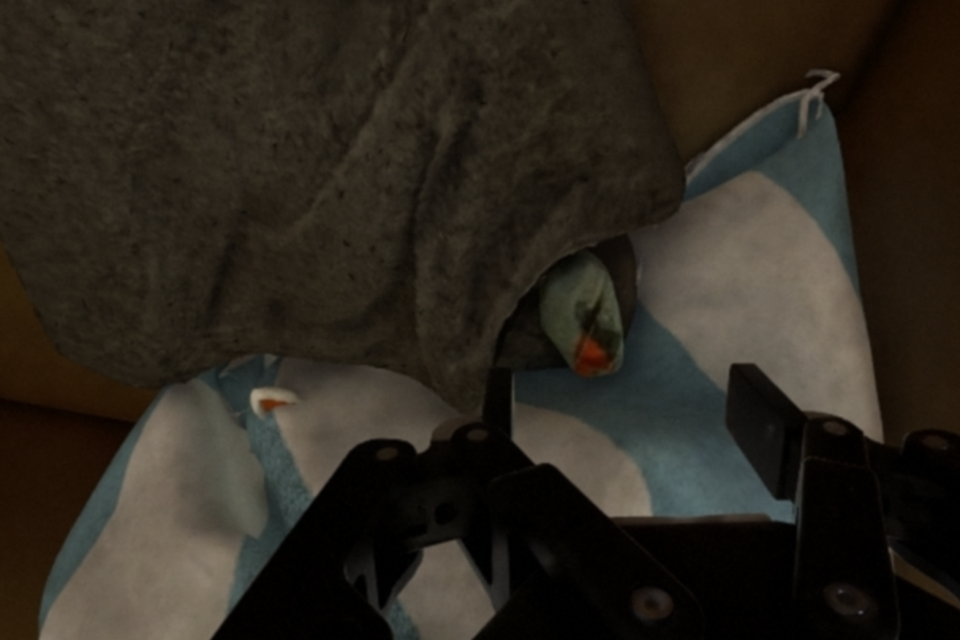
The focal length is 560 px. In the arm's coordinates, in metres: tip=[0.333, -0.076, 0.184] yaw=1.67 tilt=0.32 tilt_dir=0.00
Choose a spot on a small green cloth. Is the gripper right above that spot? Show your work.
Small green cloth: pixel (579, 321)
Where the gripper would land: (587, 205)
Error right in the picture: about -0.005 m
Error up in the picture: about -0.037 m
Picture right, in the arm's axes = (cos(yaw), sin(yaw)) = (cos(1.67), sin(1.67)) = (-0.099, 0.995)
Picture up, in the arm's axes = (-sin(yaw), cos(yaw)) = (-0.995, -0.099)
Move = error right * picture right + error up * picture up = -0.005 * (-0.099, 0.995) + (-0.037) * (-0.995, -0.099) = (0.037, -0.001) m
Target = tip + move = (0.333, -0.076) + (0.037, -0.001) = (0.370, -0.077) m
Length of the move = sqrt(0.037^2 + (-0.001)^2) = 0.037 m
Lined up (within 0.02 m)? 0.037 >= 0.02, so no
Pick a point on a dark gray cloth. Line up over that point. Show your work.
Dark gray cloth: pixel (343, 154)
Where the gripper would land: (587, 205)
Error right in the picture: about -0.098 m
Error up in the picture: about 0.044 m
Picture right, in the arm's axes = (cos(yaw), sin(yaw)) = (cos(1.67), sin(1.67)) = (-0.099, 0.995)
Picture up, in the arm's axes = (-sin(yaw), cos(yaw)) = (-0.995, -0.099)
Move = error right * picture right + error up * picture up = -0.098 * (-0.099, 0.995) + 0.044 * (-0.995, -0.099) = (-0.034, -0.102) m
Target = tip + move = (0.333, -0.076) + (-0.034, -0.102) = (0.299, -0.178) m
Length of the move = sqrt((-0.034)^2 + (-0.102)^2) = 0.108 m
Lined up before the move (within 0.02 m)? 0.108 >= 0.02, so no
